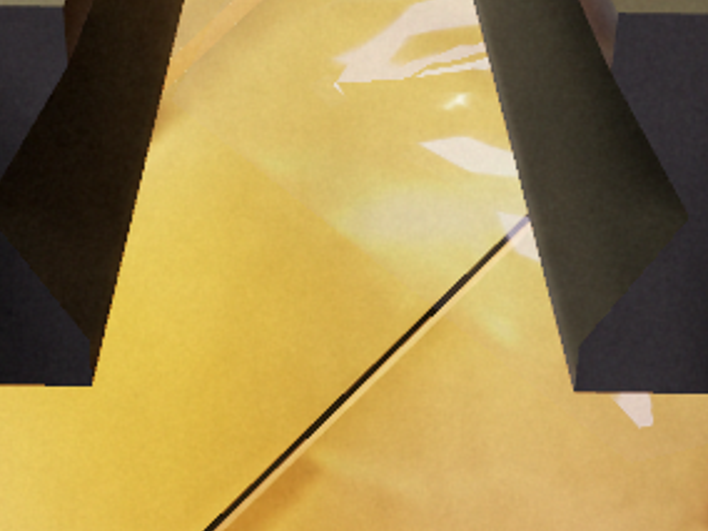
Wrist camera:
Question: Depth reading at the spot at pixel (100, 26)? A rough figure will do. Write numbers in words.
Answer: ten centimetres

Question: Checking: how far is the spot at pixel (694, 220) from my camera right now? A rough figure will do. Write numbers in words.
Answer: seven centimetres

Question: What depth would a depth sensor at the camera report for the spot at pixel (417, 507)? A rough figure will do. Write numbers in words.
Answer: nineteen centimetres

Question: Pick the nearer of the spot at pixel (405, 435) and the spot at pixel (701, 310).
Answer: the spot at pixel (701, 310)

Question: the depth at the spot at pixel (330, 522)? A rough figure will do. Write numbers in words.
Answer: nineteen centimetres

